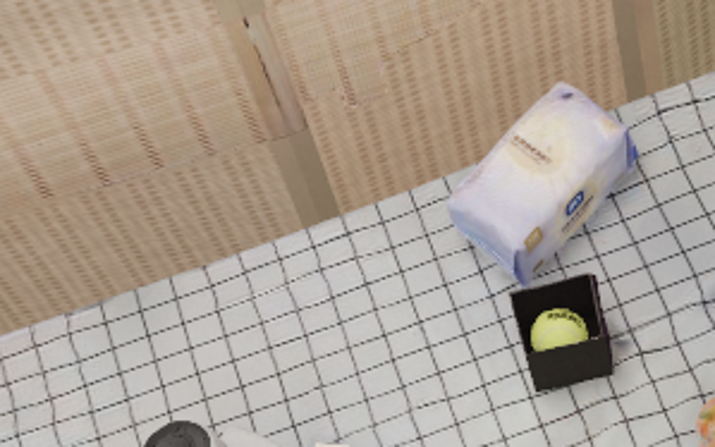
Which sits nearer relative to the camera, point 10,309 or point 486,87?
point 486,87

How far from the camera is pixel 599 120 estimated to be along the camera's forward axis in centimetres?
229.9

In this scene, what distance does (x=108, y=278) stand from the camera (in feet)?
9.443

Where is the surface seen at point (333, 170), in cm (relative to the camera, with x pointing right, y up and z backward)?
(-3.6, 7.8, -272.9)

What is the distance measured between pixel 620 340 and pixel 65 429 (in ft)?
2.326

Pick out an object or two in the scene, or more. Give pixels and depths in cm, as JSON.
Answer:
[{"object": "black box", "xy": [577, 288], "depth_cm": 221.0}]

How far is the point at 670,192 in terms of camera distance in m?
2.340

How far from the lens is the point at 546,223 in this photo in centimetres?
226.0

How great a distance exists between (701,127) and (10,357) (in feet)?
3.102

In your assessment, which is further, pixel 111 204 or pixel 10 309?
pixel 10 309

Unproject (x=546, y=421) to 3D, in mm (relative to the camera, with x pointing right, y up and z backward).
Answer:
(227, -239, -2225)

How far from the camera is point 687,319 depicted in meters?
2.254

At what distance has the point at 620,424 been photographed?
7.231 feet

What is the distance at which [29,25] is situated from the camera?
2.300 meters

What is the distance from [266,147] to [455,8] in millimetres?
342

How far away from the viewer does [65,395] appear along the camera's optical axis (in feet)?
7.753

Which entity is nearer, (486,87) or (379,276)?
(379,276)

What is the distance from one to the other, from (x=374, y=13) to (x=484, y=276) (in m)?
0.391
